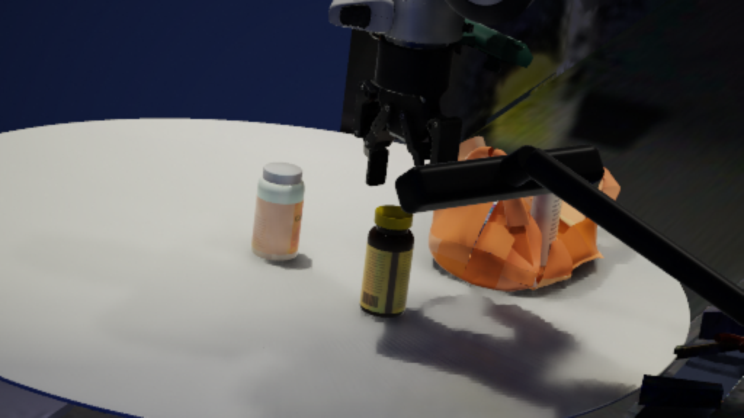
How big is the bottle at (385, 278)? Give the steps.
Actual size ~ 9.3 cm
Endpoints: (381, 317), (392, 229)
Size in the image = sqrt((392 - 381)**2 + (317 - 229)**2) = 89 px
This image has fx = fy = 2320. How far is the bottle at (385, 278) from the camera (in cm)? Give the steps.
Depth = focal length * actual size / size in the image = 2320 * 9.3 / 89 = 242.4 cm
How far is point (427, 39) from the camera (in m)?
2.24
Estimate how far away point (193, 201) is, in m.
2.63
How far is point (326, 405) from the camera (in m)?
2.15
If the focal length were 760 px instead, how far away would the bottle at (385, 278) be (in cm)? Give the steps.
Depth = focal length * actual size / size in the image = 760 * 9.3 / 89 = 79.4 cm
